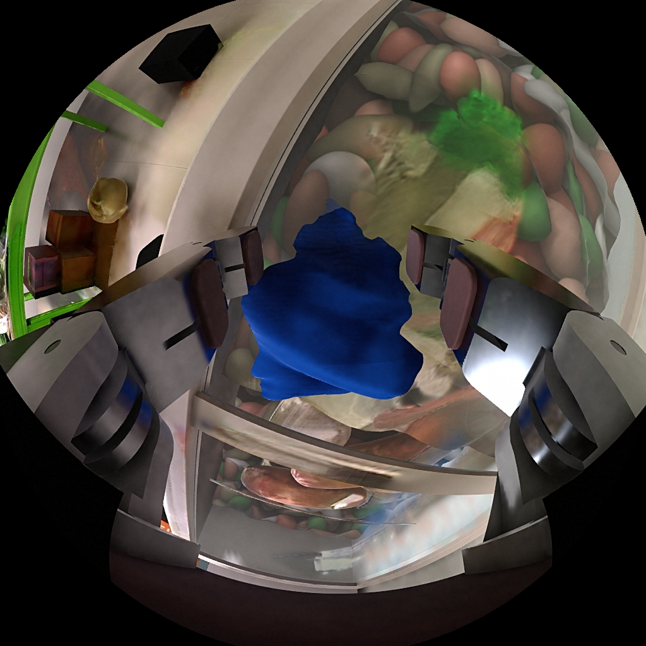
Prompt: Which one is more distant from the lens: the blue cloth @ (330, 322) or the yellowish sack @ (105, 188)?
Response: yellowish sack

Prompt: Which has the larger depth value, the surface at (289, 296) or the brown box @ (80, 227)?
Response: brown box @ (80, 227)

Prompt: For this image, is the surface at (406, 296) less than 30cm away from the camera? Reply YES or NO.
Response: YES.

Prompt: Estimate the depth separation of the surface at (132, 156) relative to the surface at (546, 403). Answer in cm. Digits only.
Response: 77.2

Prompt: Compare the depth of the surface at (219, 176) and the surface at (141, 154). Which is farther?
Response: surface at (141, 154)

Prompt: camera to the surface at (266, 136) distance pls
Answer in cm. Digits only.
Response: 12.8

